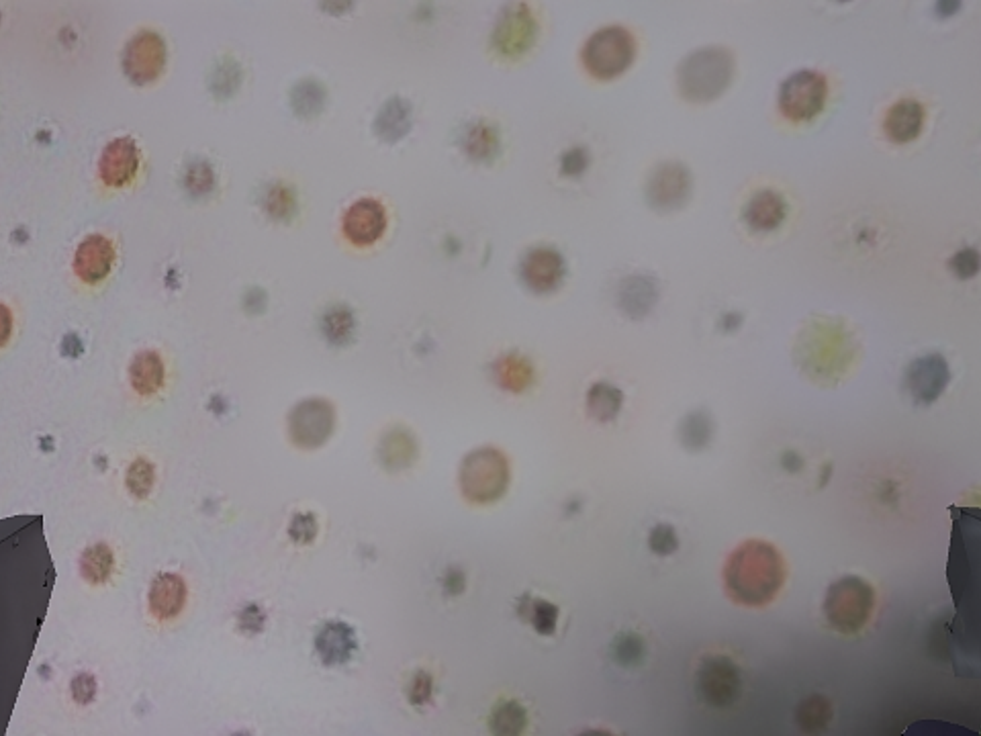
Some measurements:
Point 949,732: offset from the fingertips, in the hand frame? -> right 0.080 m, down 0.066 m, forward 0.106 m
